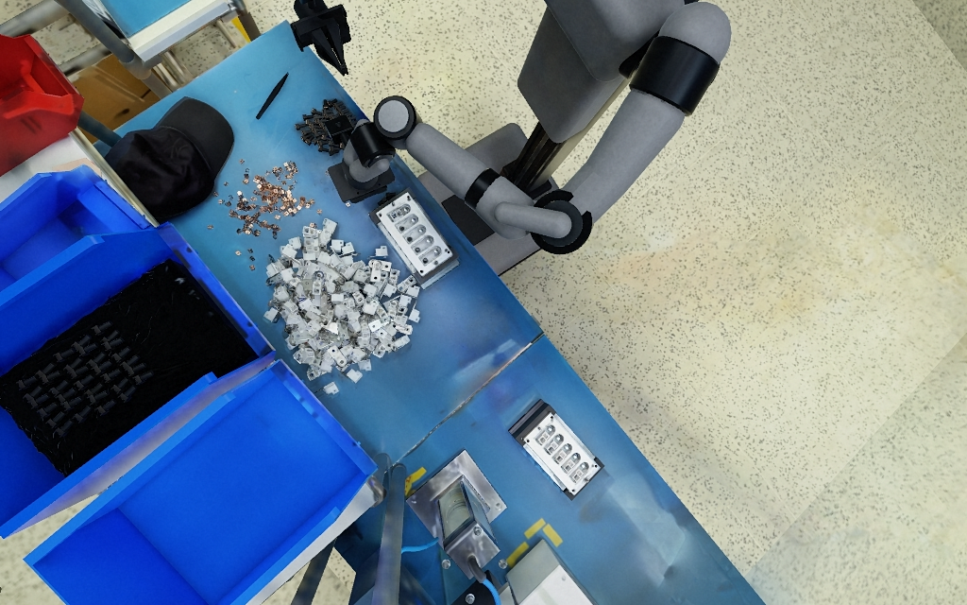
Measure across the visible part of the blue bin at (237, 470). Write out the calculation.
True span ≈ 20.2 cm
Edges: (151, 452), (263, 587)
Apparent span = √((263 − 151)² + (587 − 452)²) = 175 px
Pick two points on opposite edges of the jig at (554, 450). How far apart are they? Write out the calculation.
True span ≈ 10.0 cm
Edges: (539, 464), (573, 433)
Apparent span = √((573 − 539)² + (464 − 433)²) = 46 px
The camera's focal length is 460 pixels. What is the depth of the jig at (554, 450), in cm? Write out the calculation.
Depth = focal length × true span ÷ apparent span = 460 × 10.0 ÷ 46 = 100.0 cm
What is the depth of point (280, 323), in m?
0.951
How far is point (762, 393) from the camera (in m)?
2.060
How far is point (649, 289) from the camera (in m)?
2.018
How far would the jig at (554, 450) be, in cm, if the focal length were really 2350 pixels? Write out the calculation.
Depth = focal length × true span ÷ apparent span = 2350 × 10.0 ÷ 46 = 510.9 cm
